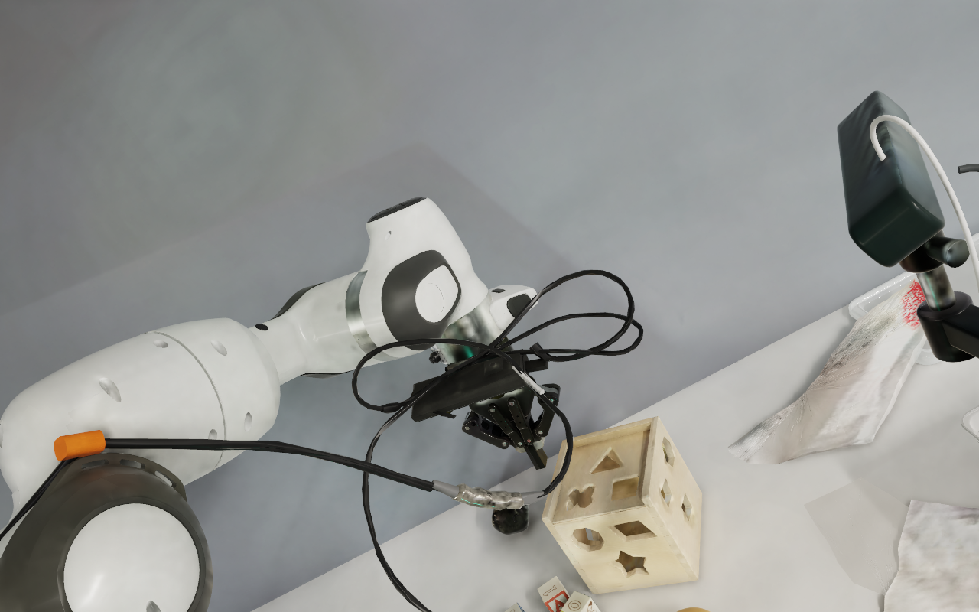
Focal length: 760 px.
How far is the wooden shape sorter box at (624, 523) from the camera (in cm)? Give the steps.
Physical size ≈ 19.8 cm
Opposite edges: (611, 427), (633, 589)
Size in pixels = √((633 - 611)² + (589 - 427)²) = 163 px
Depth = focal length · physical size / size in pixels = 760 · 19.8 / 163 = 92.3 cm
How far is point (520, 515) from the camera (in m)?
1.124
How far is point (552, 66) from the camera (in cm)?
102.5
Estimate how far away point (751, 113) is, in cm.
106.7
